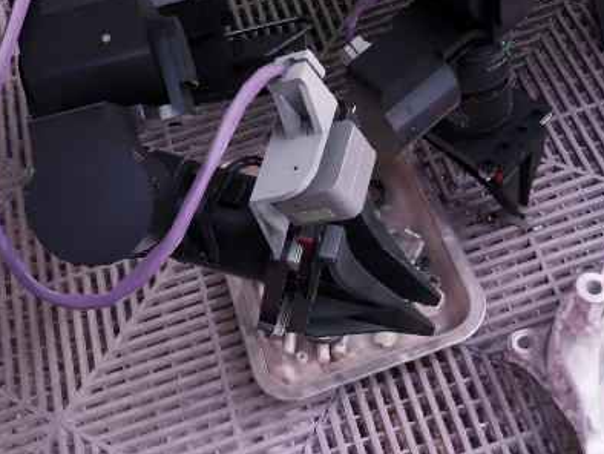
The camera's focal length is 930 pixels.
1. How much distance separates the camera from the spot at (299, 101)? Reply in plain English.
Close to 43.4 cm.
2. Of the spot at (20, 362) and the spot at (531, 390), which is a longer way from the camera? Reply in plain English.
the spot at (20, 362)
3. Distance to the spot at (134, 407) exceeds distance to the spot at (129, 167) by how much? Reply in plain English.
I'd say 35.6 cm.
